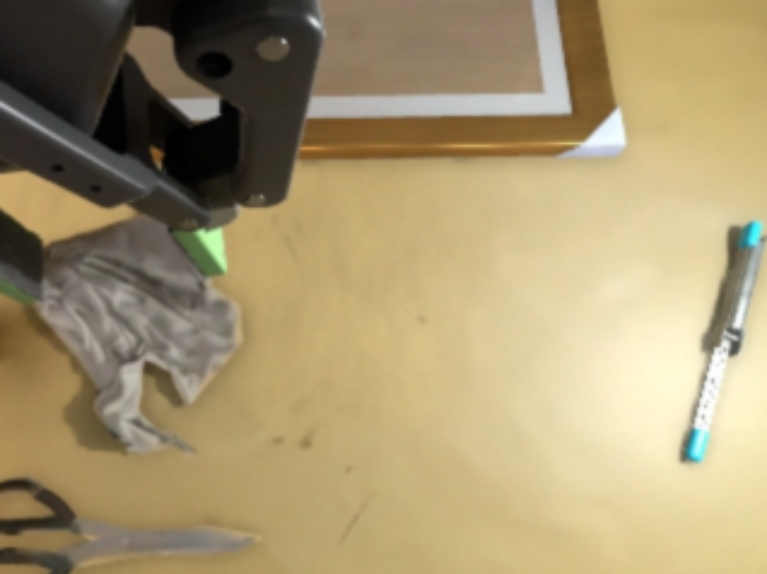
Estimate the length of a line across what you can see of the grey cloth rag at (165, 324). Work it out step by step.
Actual span: about 10.4 cm
Endpoints: (86, 371), (220, 292)
Span in the image = sqrt((220 - 86)^2 + (371 - 292)^2) = 156 px
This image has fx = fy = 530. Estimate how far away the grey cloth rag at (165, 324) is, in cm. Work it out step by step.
Depth = focal length * actual span / span in the image = 530 * 10.4 / 156 = 35.3 cm
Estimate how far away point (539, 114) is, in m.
0.404
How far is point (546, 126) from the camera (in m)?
0.395
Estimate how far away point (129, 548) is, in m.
0.326
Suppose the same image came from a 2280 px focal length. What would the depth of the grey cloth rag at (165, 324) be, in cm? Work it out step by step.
Depth = focal length * actual span / span in the image = 2280 * 10.4 / 156 = 152.0 cm
